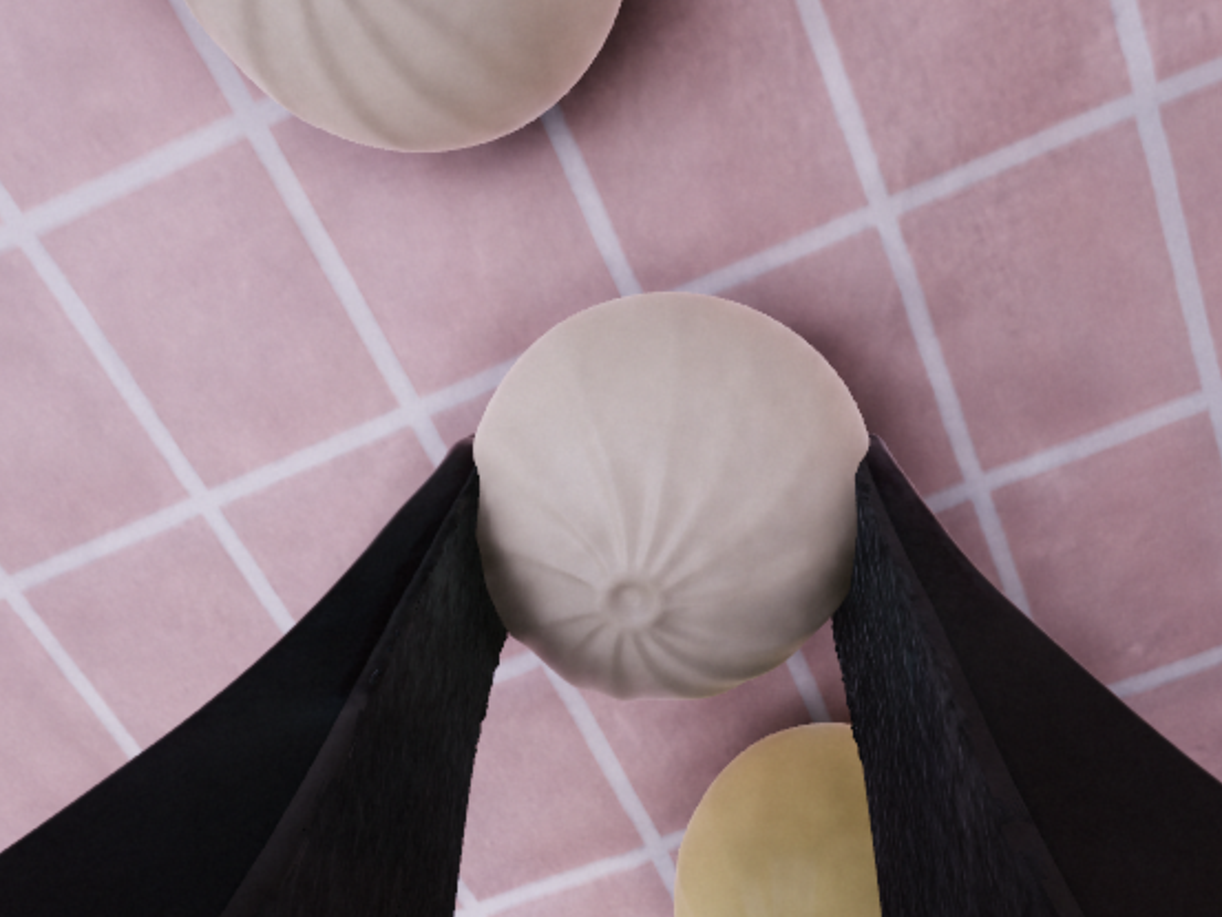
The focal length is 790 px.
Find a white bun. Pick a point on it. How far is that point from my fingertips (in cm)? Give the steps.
Where the fingertips would meet: at (672, 473), depth ≈ 10.7 cm
White bun: at (615, 434), depth ≈ 8.0 cm
Forward = object depth - fingertip depth = 8.0 - 10.7 = -2.7 cm
Right of the fingertips ≈ -0.5 cm
Down from the fingertips ≈ -0.6 cm
Total distance = √(forward² + right² + down²) = √((-2.7)² + (-0.5)² + (-0.6)²) = 2.8 cm
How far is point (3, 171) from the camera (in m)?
0.113
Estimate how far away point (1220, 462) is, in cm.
12.8
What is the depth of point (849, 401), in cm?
9.4
